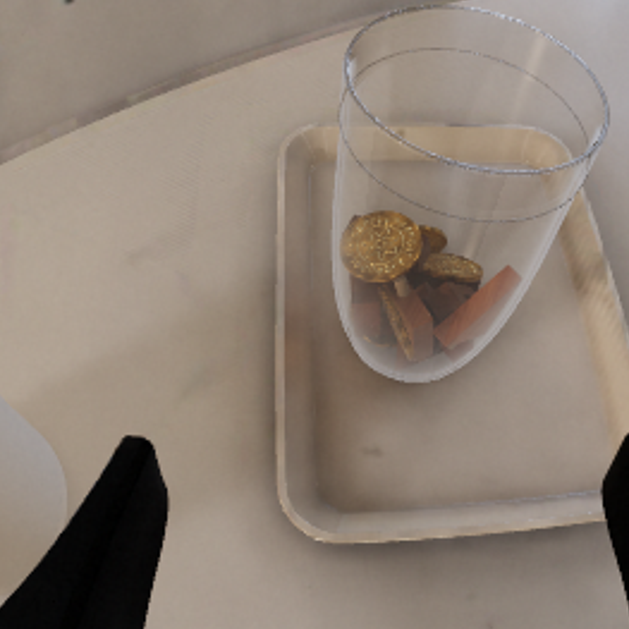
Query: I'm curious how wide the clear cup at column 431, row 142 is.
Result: About 7.8cm.
